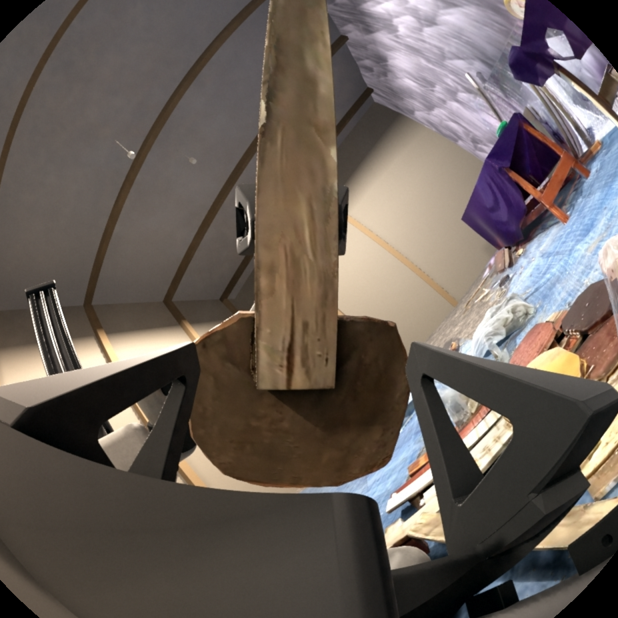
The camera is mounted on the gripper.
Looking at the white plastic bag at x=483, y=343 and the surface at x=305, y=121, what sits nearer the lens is the surface at x=305, y=121.
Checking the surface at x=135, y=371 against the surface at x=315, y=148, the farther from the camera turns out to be the surface at x=315, y=148.
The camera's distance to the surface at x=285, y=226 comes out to 7 inches.
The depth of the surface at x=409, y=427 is 54 inches.
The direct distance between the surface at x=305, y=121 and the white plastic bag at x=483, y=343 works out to 43 inches.
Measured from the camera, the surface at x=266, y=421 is 8 inches away.
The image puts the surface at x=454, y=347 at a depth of 66 inches.
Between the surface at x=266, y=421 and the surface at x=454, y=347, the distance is 71 inches.
